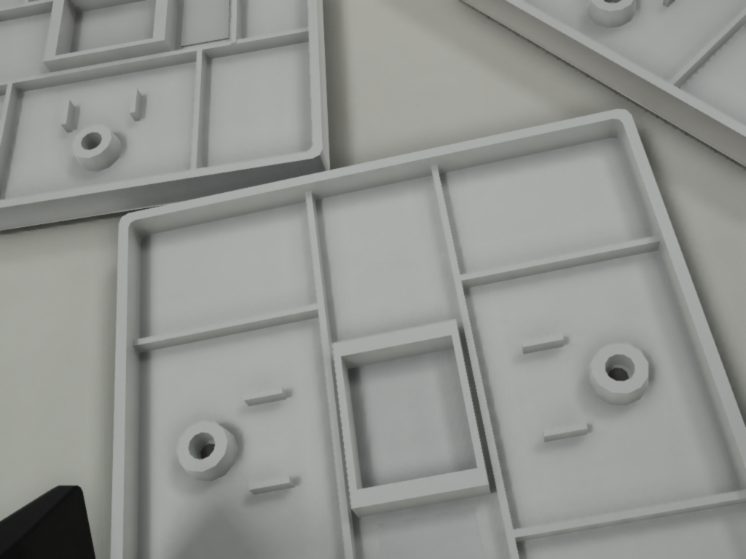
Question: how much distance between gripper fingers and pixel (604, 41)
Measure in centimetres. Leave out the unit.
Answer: 9.4

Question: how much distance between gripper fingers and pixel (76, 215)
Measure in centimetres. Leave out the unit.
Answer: 9.2

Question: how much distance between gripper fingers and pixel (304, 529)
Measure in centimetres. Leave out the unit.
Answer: 2.4

